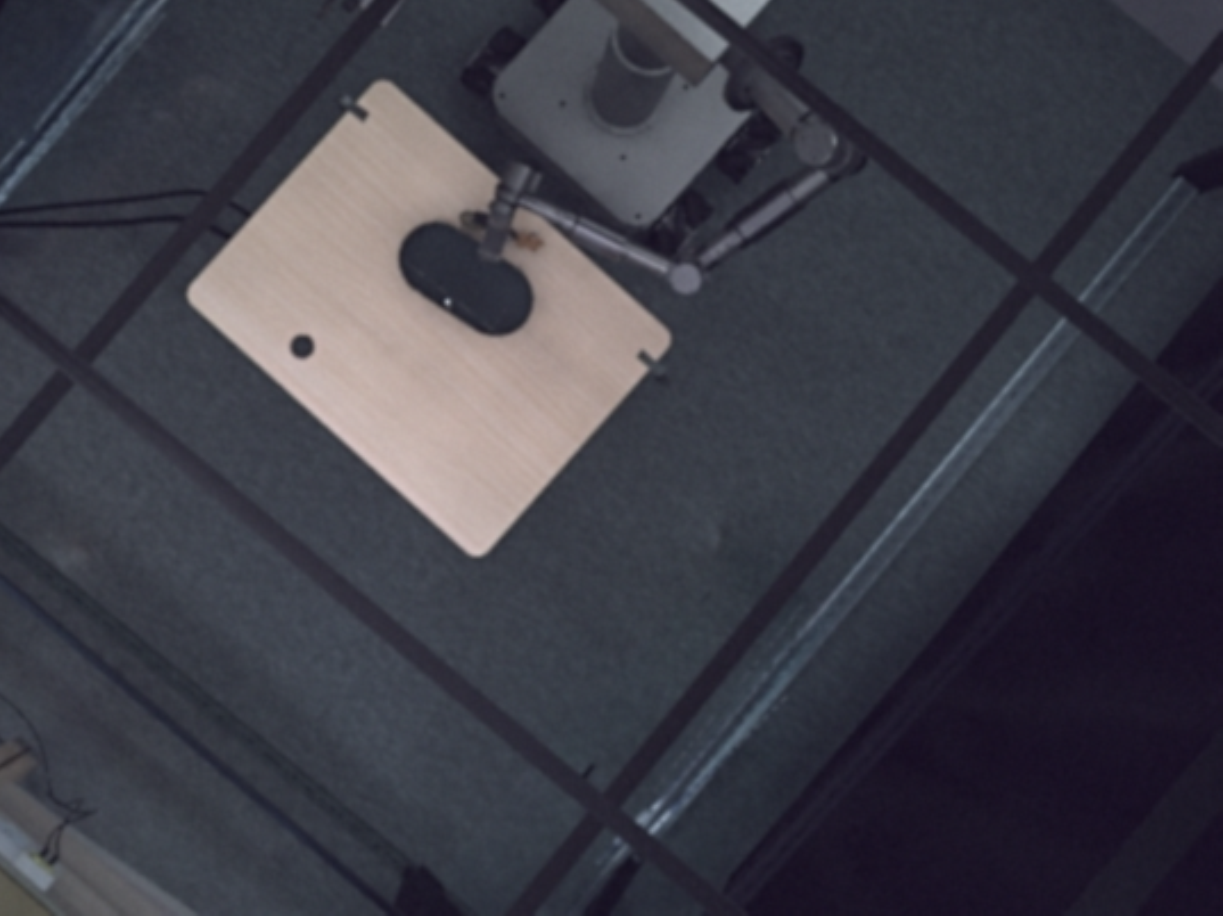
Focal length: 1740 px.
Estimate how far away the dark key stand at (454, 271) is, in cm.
351.5
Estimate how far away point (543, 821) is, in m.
4.191
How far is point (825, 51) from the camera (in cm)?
432.7
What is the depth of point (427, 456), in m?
3.498
